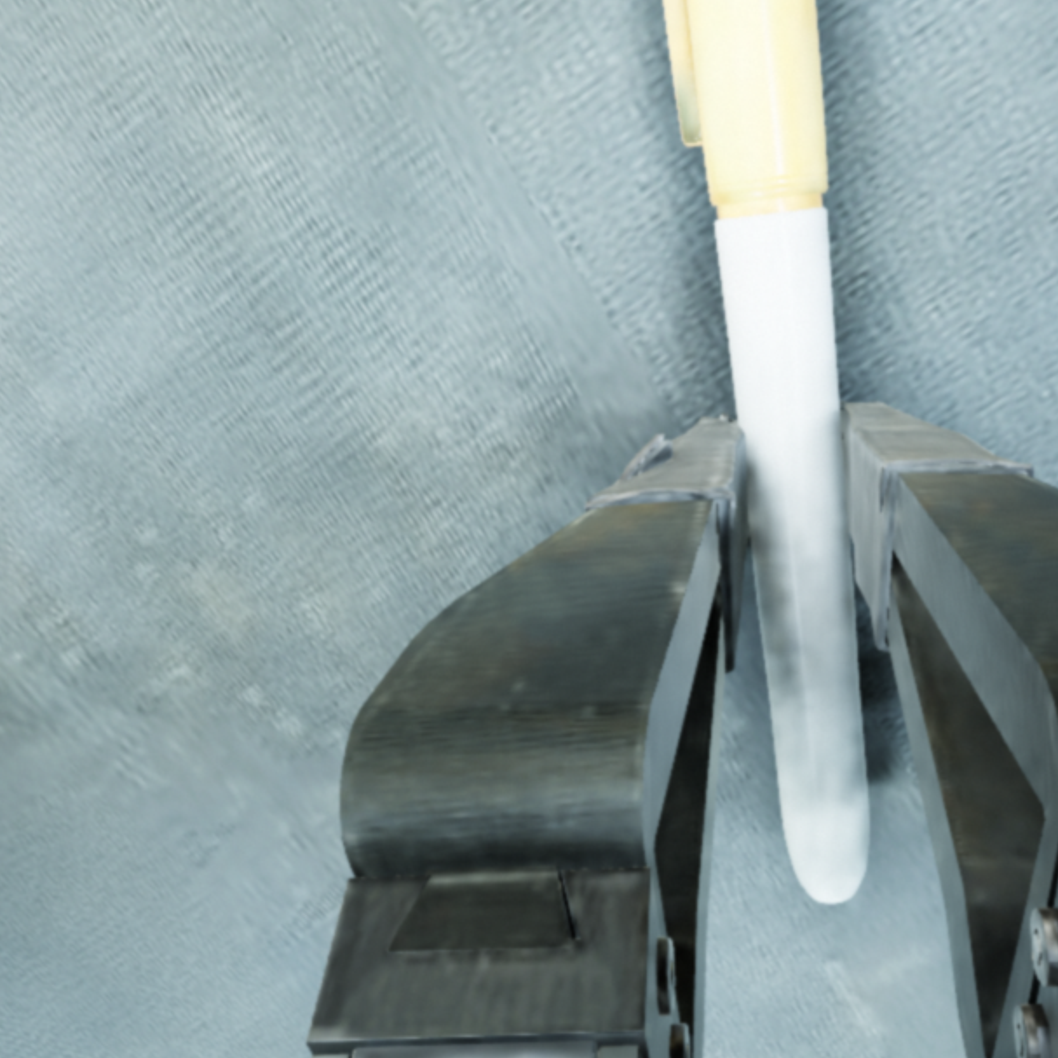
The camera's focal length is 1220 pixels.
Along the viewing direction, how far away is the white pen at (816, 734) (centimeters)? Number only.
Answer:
15
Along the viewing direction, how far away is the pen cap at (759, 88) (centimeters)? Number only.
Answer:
12
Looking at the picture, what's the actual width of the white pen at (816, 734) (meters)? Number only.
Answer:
0.01
